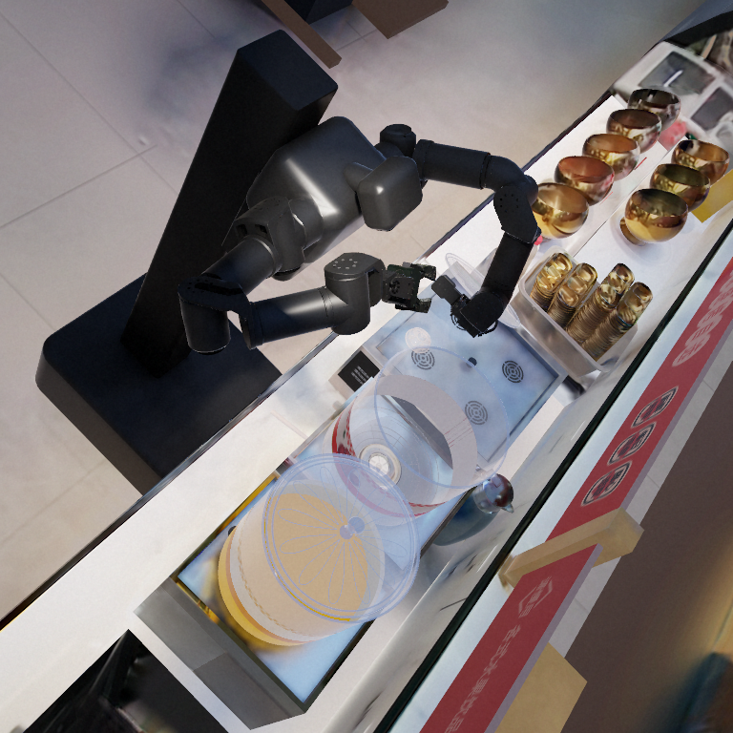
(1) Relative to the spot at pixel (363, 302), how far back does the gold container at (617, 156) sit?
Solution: about 1.55 m
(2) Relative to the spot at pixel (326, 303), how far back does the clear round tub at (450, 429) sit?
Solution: about 0.40 m
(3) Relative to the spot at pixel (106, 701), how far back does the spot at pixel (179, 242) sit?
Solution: about 0.65 m
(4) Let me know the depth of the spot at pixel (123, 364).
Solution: about 2.65 m
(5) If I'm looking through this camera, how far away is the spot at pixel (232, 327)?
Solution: about 2.88 m
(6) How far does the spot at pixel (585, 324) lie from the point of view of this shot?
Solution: about 2.43 m
